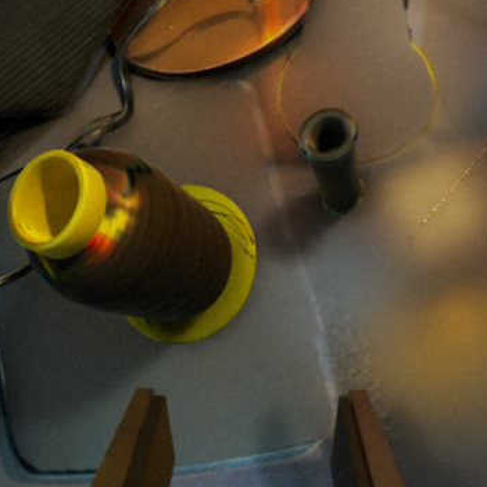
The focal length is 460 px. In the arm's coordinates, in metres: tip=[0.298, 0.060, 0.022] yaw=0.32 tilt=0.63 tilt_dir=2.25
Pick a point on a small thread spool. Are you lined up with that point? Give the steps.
Small thread spool: pixel (328, 129)
Spot straight below the gripper: (305, 394)
Offset right in the image ≈ 0.018 m
Offset up in the image ≈ 0.093 m
Image right, in the arm's axes = (cos(yaw), sin(yaw)) = (cos(0.32), sin(0.32)) = (0.949, 0.315)
Image up, in the arm's axes = (-sin(yaw), cos(yaw)) = (-0.315, 0.949)
Move = offset right × image right + offset up × image up = 0.018 × (0.949, 0.315) + 0.093 × (-0.315, 0.949) = (-0.012, 0.094) m
Target = tip + move = (0.298, 0.060) + (-0.012, 0.094) = (0.286, 0.154) m
Distance to move = √((-0.012)² + 0.094²) = 0.095 m
Lined up (within 0.02 m)? 0.095 ≥ 0.02, so no
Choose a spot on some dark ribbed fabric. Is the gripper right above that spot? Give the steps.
Dark ribbed fabric: pixel (10, 54)
Spot straight below the gripper: (305, 394)
Offset right in the image ≈ -0.152 m
Offset up in the image ≈ 0.170 m
Image right, in the arm's axes = (cos(yaw), sin(yaw)) = (cos(0.32), sin(0.32)) = (0.949, 0.315)
Image up, in the arm's axes = (-sin(yaw), cos(yaw)) = (-0.315, 0.949)
Move = offset right × image right + offset up × image up = -0.152 × (0.949, 0.315) + 0.170 × (-0.315, 0.949) = (-0.198, 0.113) m
Target = tip + move = (0.298, 0.060) + (-0.198, 0.113) = (0.100, 0.173) m
Distance to move = √((-0.198)² + 0.113²) = 0.228 m
Lined up (within 0.02 m)? 0.228 ≥ 0.02, so no
